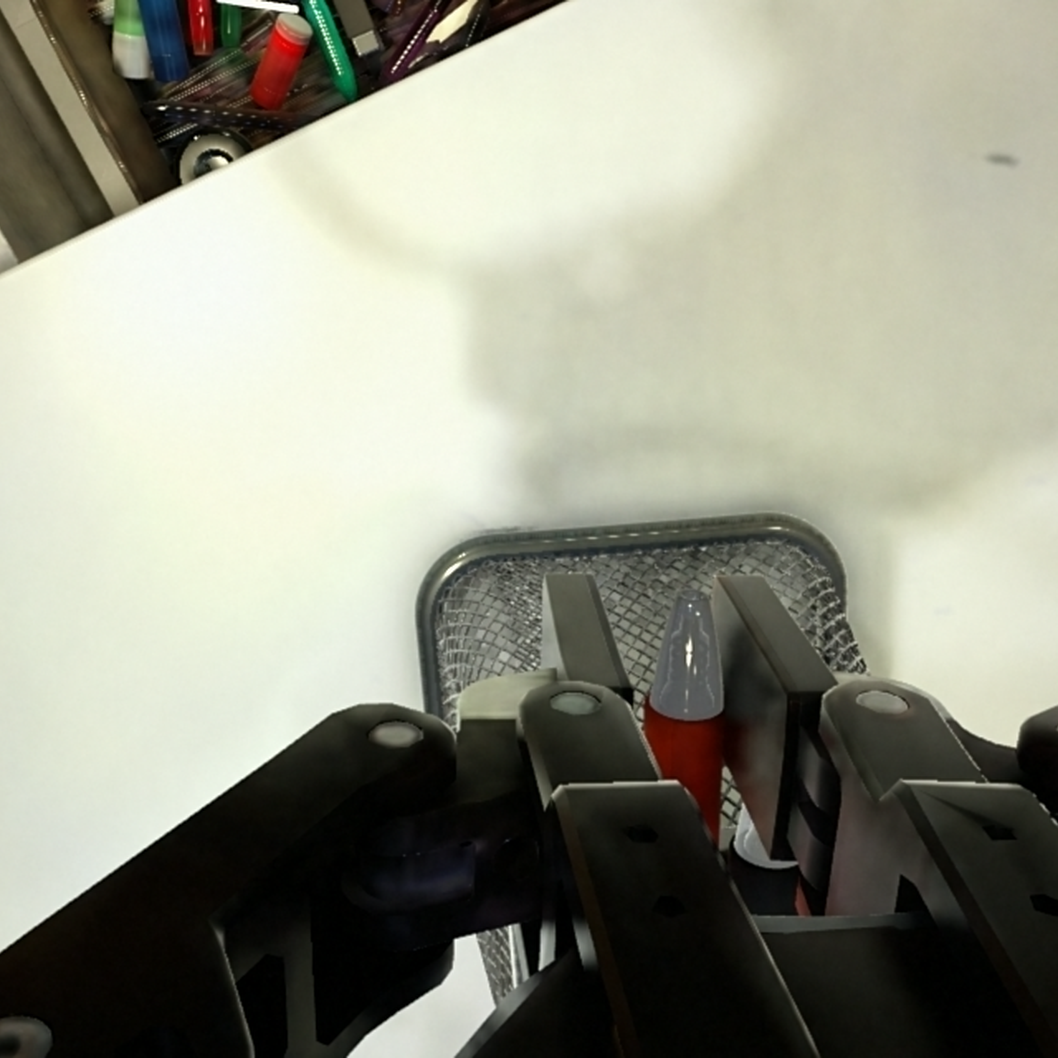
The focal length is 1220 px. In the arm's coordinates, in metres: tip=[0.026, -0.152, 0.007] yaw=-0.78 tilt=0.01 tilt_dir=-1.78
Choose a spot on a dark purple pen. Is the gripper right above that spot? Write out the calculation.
Dark purple pen: at (409, 45)
Going straight down, the gripper lands at: (564, 442)
Offset right in the picture ≈ -0.038 m
Offset up in the picture ≈ 0.094 m
Picture right, in the arm's axes = (cos(yaw), sin(yaw)) = (cos(-0.78), sin(-0.78)) = (0.711, -0.703)
Picture up, in the arm's axes = (-sin(yaw), cos(yaw)) = (0.703, 0.711)
Move = offset right × picture right + offset up × picture up = -0.038 × (0.711, -0.703) + 0.094 × (0.703, 0.711) = (0.039, 0.094) m
New position = tip + move = (0.026, -0.152) + (0.039, 0.094) = (0.065, -0.058) m
Length of the move = √(0.039² + 0.094²) = 0.102 m
Lined up (within 0.02 m)? 0.102 ≥ 0.02, so no
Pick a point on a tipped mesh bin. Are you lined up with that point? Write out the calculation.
Tipped mesh bin: at (514, 549)
Going straight down, the gripper lands at: (564, 442)
Offset right in the picture ≈ -0.011 m
Offset up in the picture ≈ -0.023 m
Picture right, in the arm's axes = (cos(yaw), sin(yaw)) = (cos(-0.78), sin(-0.78)) = (0.711, -0.703)
Picture up, in the arm's axes = (-sin(yaw), cos(yaw)) = (0.703, 0.711)
Move = offset right × picture right + offset up × picture up = -0.011 × (0.711, -0.703) + (-0.023) × (0.703, 0.711) = (-0.024, -0.009) m
New position = tip + move = (0.026, -0.152) + (-0.024, -0.009) = (0.002, -0.161) m
Length of the move = √((-0.024)² + (-0.009)²) = 0.026 m
Lined up (within 0.02 m)? 0.026 ≥ 0.02, so no
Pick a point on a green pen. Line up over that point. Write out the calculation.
Green pen: at (341, 66)
Going straight down, the gripper lands at: (564, 442)
Offset right in the picture ≈ -0.067 m
Offset up in the picture ≈ 0.084 m
Picture right, in the arm's axes = (cos(yaw), sin(yaw)) = (cos(-0.78), sin(-0.78)) = (0.711, -0.703)
Picture up, in the arm's axes = (-sin(yaw), cos(yaw)) = (0.703, 0.711)
Move = offset right × picture right + offset up × picture up = -0.067 × (0.711, -0.703) + 0.084 × (0.703, 0.711) = (0.011, 0.107) m
New position = tip + move = (0.026, -0.152) + (0.011, 0.107) = (0.037, -0.045) m
Length of the move = √(0.011² + 0.107²) = 0.108 m
Lined up already (within 0.02 m)? 0.108 ≥ 0.02, so no
